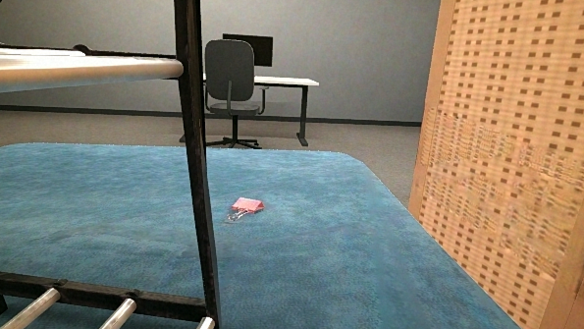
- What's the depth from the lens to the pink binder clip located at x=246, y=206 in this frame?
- It's about 507 millimeters away.
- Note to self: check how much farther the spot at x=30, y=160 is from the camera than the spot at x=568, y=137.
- Around 132 millimeters deeper.
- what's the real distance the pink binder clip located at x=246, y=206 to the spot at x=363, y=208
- It's about 169 millimeters.
